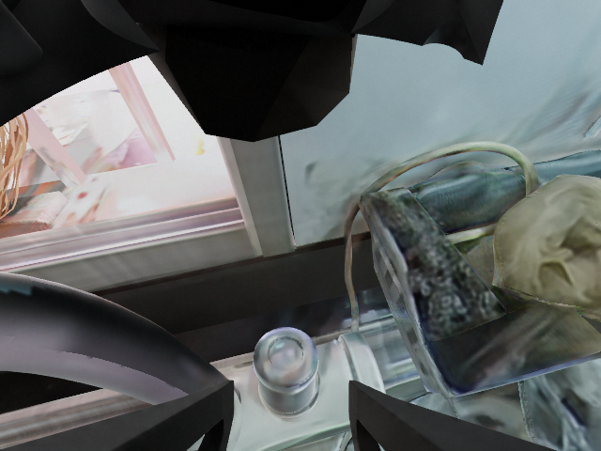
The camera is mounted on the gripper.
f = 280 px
Measured along its longest side, the dark mottled slab is about 0.100 m.
The estimated width of the dark mottled slab is 0.046 m.
Between the dark mottled slab and the silver tap knob, the greater distance from the camera belongs to the dark mottled slab.
